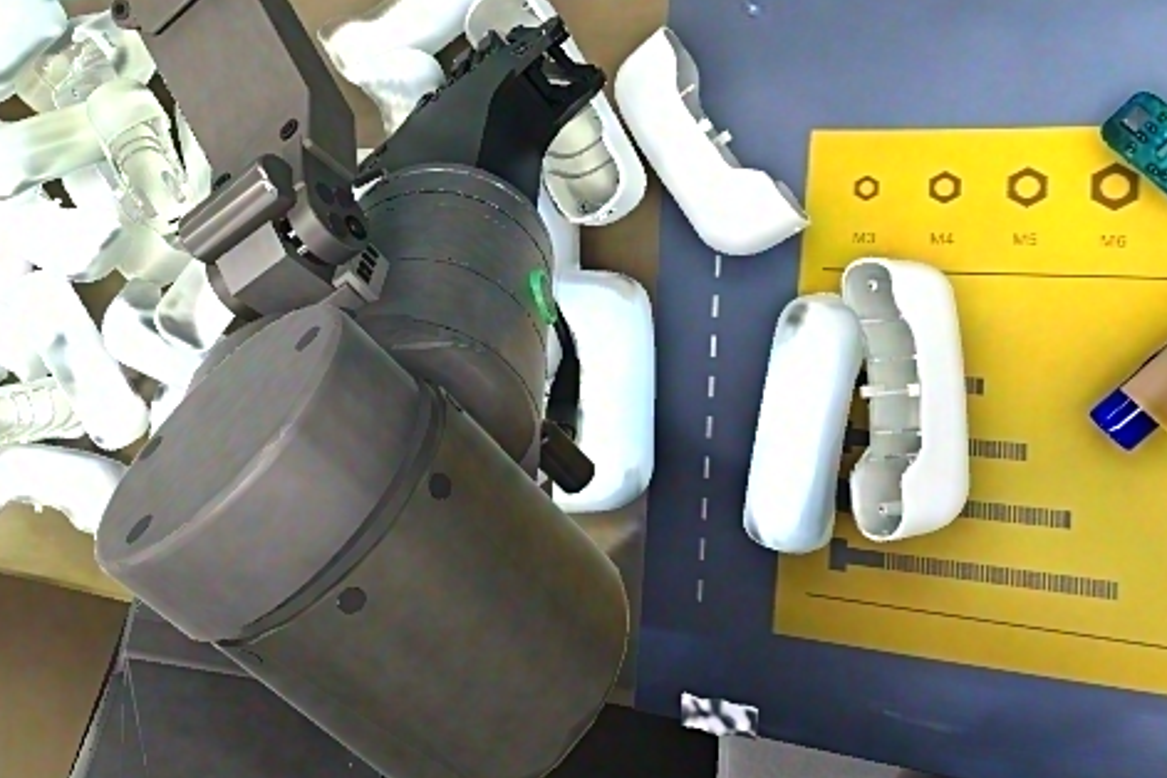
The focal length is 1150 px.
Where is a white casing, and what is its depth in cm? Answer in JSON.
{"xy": [811, 377], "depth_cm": 40.4}
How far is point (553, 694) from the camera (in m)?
0.191
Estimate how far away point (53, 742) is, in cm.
160.0
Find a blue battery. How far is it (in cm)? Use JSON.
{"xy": [1145, 395], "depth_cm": 37.2}
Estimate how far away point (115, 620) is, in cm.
156.7
